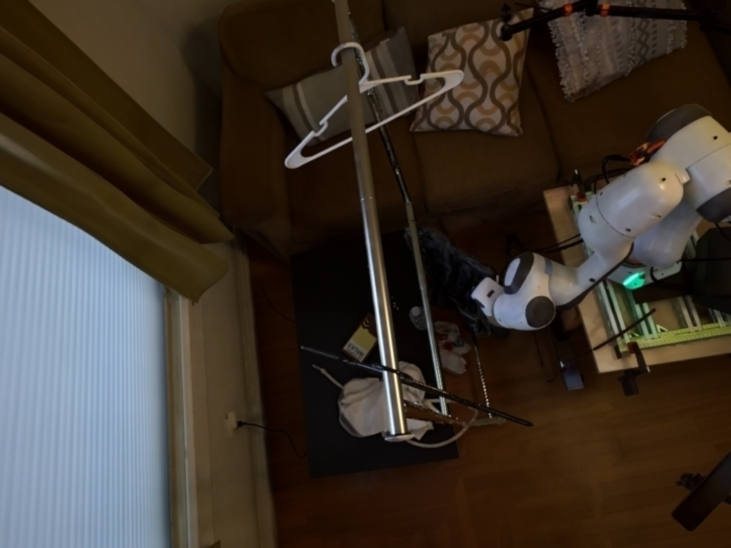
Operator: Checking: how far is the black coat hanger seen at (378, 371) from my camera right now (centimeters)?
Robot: 74 cm.
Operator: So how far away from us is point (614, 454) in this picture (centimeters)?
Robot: 196 cm.
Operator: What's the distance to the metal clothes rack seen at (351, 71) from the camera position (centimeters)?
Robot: 80 cm.
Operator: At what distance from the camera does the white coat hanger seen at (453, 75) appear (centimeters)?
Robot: 98 cm.
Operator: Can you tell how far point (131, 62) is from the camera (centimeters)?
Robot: 199 cm.
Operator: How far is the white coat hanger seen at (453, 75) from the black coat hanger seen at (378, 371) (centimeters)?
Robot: 63 cm.
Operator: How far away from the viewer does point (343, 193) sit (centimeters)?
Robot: 212 cm.
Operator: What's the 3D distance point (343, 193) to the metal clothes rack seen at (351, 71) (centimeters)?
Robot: 132 cm.
